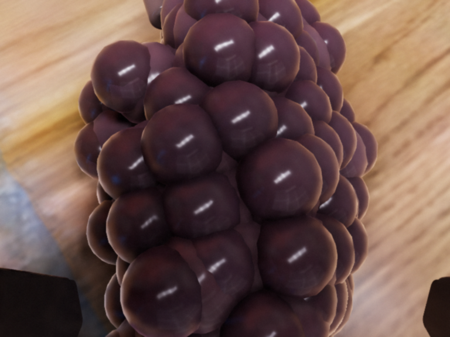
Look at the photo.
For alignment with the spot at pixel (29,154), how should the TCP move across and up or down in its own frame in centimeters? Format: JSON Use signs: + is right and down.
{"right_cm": -7.3, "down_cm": -0.7}
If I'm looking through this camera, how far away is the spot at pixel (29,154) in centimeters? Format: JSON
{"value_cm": 14.4}
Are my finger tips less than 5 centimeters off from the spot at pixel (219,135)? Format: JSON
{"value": true}
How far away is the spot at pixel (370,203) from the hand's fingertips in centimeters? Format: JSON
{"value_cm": 7.2}
